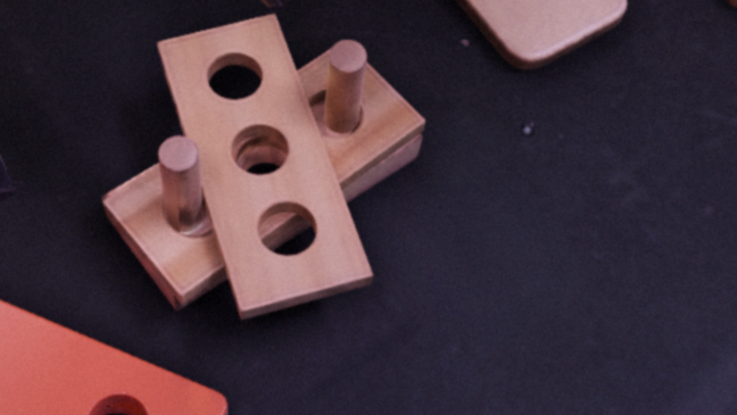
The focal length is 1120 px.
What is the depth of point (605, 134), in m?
0.270
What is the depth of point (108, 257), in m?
0.254
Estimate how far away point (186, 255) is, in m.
0.237
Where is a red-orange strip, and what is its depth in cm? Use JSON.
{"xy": [27, 413], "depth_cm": 22.5}
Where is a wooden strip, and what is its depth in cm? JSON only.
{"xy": [194, 263], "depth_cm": 23.7}
